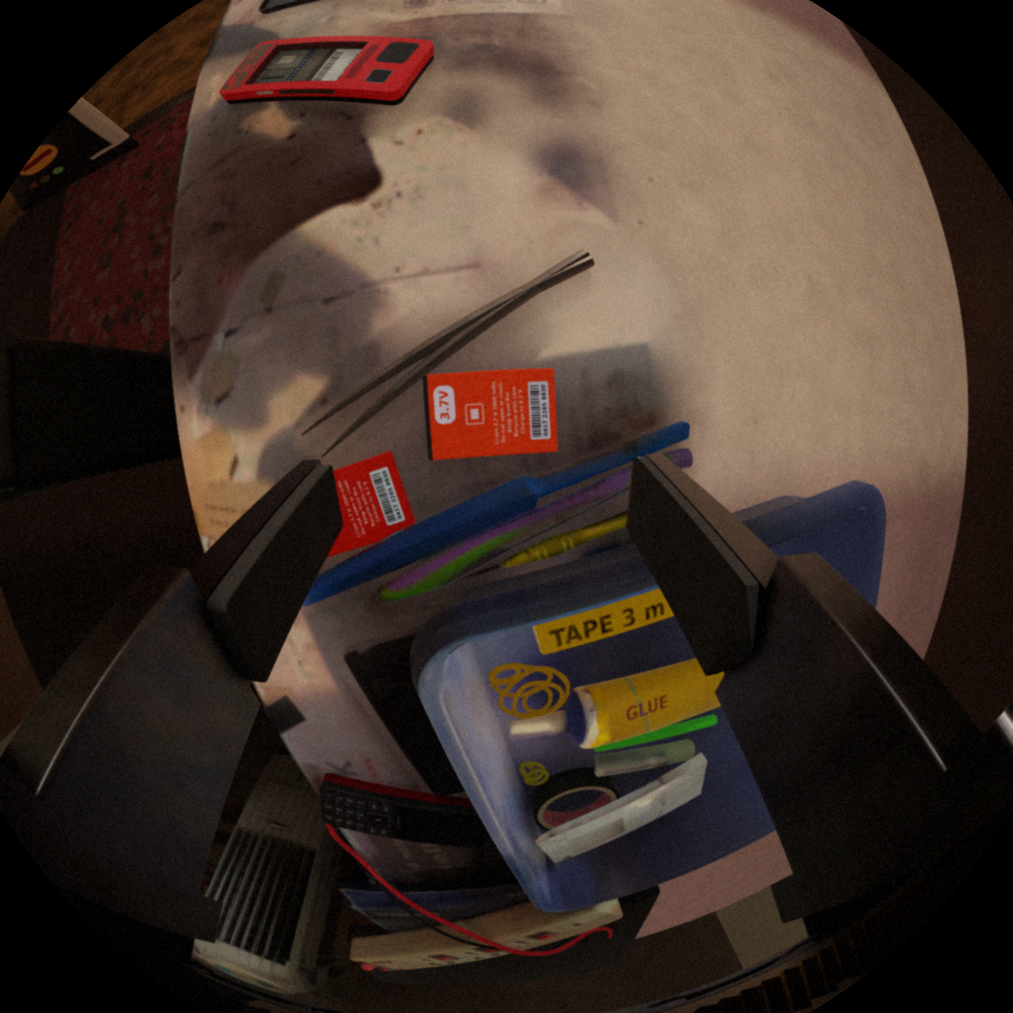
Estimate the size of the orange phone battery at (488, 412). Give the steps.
Actual span ≈ 5.2 cm
Endpoints: (425, 417), (555, 408)
Span in pixels = √((555 − 425)² + (417 − 408)²) = 130 px
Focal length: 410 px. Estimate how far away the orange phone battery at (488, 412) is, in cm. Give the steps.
Depth = focal length × actual span / span in pixels = 410 × 5.2 / 130 = 16.4 cm
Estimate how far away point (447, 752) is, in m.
0.126
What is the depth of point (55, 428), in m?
0.226
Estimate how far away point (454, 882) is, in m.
0.211
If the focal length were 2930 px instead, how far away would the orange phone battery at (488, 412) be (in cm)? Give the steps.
Depth = focal length × actual span / span in pixels = 2930 × 5.2 / 130 = 117.2 cm
